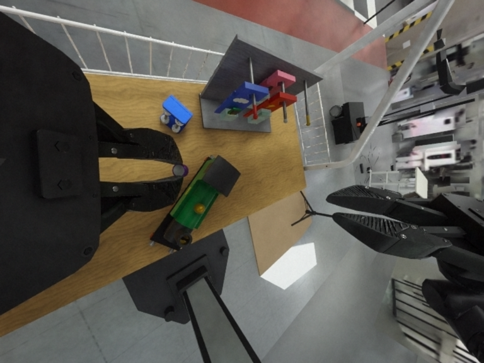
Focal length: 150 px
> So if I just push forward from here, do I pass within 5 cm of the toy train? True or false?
false
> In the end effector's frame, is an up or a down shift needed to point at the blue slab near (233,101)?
up
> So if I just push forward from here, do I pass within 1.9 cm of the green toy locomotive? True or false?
false
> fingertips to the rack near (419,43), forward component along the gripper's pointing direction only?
8.2 cm
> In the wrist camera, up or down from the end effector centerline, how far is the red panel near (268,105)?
up: 11.3 cm
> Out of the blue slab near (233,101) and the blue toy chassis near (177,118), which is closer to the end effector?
the blue toy chassis
